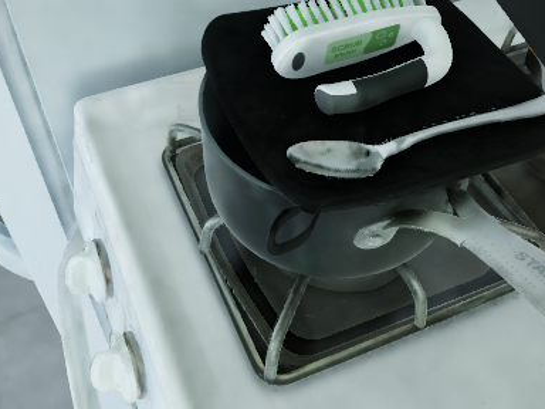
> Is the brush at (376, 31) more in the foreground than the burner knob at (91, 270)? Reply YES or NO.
YES.
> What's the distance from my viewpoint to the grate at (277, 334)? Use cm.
37.0 cm.
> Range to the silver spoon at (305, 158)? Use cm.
32.8 cm.
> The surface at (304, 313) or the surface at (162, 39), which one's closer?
The surface at (304, 313).
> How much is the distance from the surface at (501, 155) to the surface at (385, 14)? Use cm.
10.5 cm.
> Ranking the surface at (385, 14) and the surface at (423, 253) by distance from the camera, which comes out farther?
The surface at (423, 253).
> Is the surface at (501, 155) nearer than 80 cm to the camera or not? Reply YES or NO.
YES.
